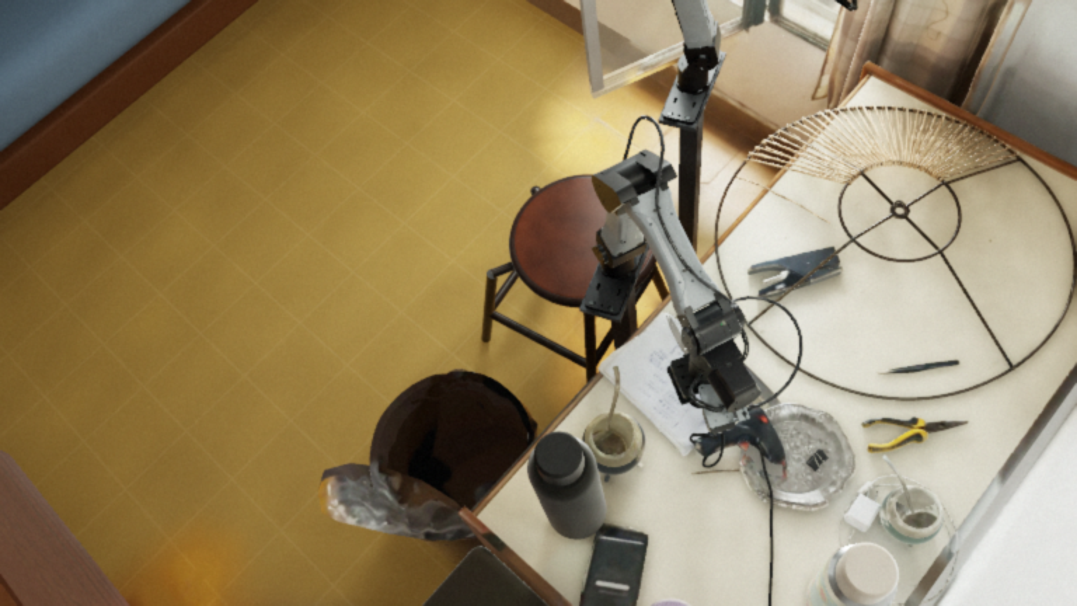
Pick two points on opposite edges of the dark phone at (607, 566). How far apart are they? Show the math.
Actual span ~ 9.1 cm
Opposite edges: (587, 563), (643, 572)
Span in pixels = sqrt((643 - 587)**2 + (572 - 563)**2) = 57 px
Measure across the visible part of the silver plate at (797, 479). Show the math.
Actual span ~ 17.2 cm
Opposite edges: (810, 408), (810, 510)
Span in pixels = 510 - 408 = 102 px
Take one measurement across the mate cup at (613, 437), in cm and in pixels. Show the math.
Actual span ~ 10.0 cm
Opposite edges: (601, 414), (631, 469)
Span in pixels = sqrt((631 - 601)**2 + (469 - 414)**2) = 63 px
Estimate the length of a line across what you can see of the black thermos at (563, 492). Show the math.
Actual span ~ 9.7 cm
Opposite edges: (538, 499), (601, 482)
Span in pixels = sqrt((601 - 538)**2 + (499 - 482)**2) = 65 px
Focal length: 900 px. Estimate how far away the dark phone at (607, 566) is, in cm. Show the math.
Depth = focal length * actual span / span in pixels = 900 * 9.1 / 57 = 143.7 cm
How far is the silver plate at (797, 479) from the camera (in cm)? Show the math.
Depth = focal length * actual span / span in pixels = 900 * 17.2 / 102 = 151.8 cm
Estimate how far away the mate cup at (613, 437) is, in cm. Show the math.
Depth = focal length * actual span / span in pixels = 900 * 10.0 / 63 = 142.9 cm
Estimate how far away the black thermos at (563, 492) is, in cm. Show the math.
Depth = focal length * actual span / span in pixels = 900 * 9.7 / 65 = 134.3 cm
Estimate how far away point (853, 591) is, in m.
1.160
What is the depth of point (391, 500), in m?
1.934
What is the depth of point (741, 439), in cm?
150.4
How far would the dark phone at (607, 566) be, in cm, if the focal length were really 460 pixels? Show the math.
Depth = focal length * actual span / span in pixels = 460 * 9.1 / 57 = 73.4 cm
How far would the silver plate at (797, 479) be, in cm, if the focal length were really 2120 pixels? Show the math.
Depth = focal length * actual span / span in pixels = 2120 * 17.2 / 102 = 357.5 cm
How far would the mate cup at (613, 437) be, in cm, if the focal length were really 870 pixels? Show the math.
Depth = focal length * actual span / span in pixels = 870 * 10.0 / 63 = 138.1 cm
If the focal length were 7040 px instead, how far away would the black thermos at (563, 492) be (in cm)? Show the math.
Depth = focal length * actual span / span in pixels = 7040 * 9.7 / 65 = 1050.6 cm
